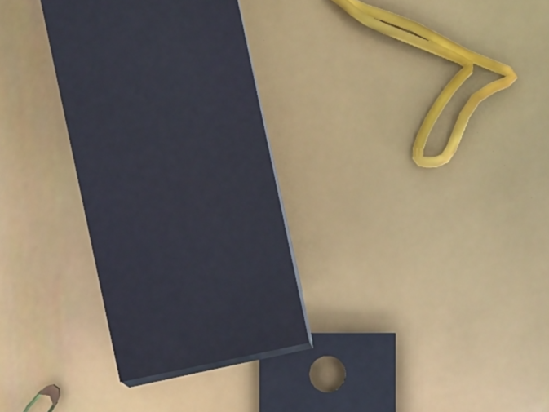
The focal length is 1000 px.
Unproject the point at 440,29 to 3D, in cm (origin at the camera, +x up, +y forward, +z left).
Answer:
(4.1, 23.3, -3.9)

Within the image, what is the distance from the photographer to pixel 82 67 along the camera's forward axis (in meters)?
0.161

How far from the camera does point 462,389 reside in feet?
0.766

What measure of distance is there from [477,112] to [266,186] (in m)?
0.089

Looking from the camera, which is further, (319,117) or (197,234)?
(319,117)

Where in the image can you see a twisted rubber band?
(435, 45)

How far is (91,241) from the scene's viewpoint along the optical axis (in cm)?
16.2

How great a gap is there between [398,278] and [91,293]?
72 mm

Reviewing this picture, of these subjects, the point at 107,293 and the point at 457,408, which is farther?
the point at 457,408

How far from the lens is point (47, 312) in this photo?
0.235m

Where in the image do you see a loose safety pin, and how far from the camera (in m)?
(48,389), 0.233 m

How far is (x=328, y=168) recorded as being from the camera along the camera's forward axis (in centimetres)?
23.4

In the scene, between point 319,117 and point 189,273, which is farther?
point 319,117

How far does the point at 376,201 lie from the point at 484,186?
2.5 centimetres

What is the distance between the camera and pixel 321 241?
0.767ft

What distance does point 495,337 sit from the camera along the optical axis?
0.765 ft

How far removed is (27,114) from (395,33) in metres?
0.087

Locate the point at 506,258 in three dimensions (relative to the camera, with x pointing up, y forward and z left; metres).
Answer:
(-0.012, 0.233, -0.054)

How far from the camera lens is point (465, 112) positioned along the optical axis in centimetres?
22.8
